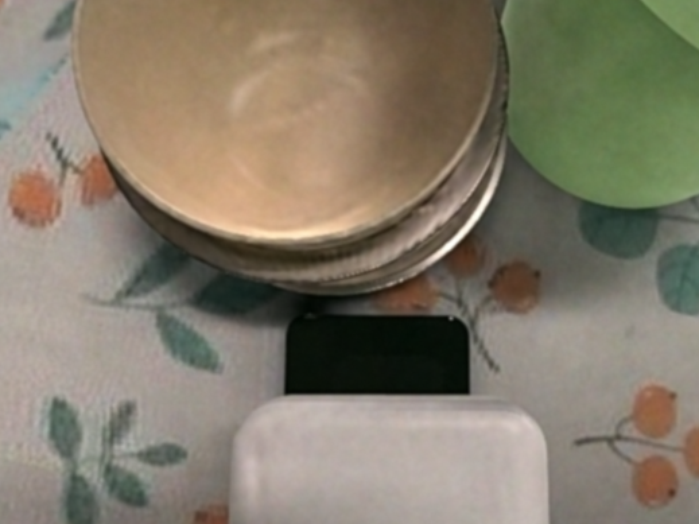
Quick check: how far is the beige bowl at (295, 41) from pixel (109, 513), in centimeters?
From the beige bowl at (295, 41) to pixel (109, 513) it is 20.3 cm.
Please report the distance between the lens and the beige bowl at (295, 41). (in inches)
Measured from the camera, the beige bowl at (295, 41) is 6.9 in away.
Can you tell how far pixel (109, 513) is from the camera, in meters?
Pixel (109, 513) has a depth from the camera of 0.166 m.
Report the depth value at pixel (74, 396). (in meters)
From where the picture was taken, pixel (74, 396) is about 0.177 m away.
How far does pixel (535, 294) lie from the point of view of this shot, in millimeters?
In this image, the depth of pixel (535, 294) is roughly 163 mm.
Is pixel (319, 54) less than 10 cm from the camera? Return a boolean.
False
